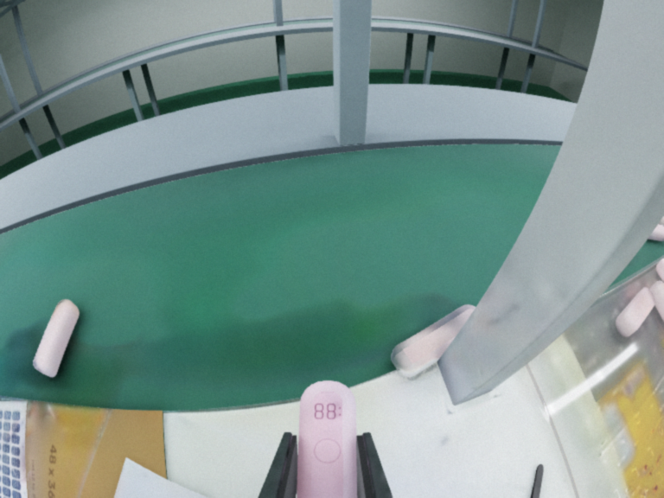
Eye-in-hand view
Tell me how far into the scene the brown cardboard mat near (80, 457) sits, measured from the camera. Approx. 160 millimetres.
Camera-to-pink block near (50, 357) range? Approx. 215 millimetres.
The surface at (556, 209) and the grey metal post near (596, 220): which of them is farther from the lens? The surface at (556, 209).
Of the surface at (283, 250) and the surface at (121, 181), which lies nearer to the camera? The surface at (283, 250).
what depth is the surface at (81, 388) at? Approx. 218 millimetres.
